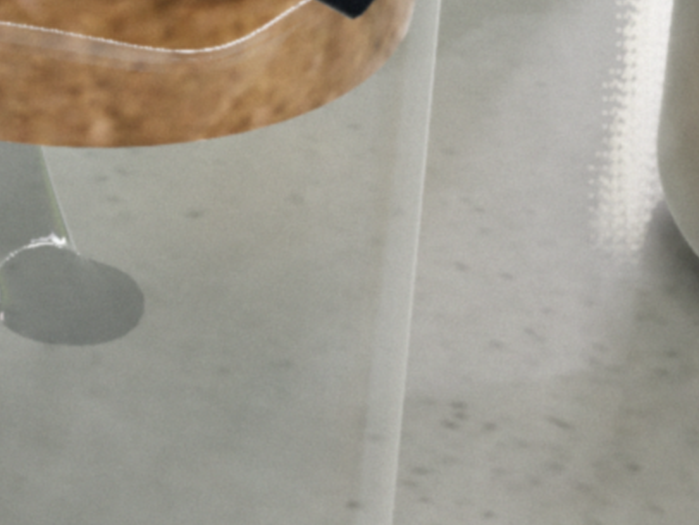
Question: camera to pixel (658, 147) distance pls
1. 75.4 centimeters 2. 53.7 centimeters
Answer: 1

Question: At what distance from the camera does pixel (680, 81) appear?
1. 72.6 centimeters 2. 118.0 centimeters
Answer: 1

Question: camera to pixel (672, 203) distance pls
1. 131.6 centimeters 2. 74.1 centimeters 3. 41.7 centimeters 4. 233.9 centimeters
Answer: 2

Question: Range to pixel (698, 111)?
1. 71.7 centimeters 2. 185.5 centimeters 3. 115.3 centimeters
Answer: 1

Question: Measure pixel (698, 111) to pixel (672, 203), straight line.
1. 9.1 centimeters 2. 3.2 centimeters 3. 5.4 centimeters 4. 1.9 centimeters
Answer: 2

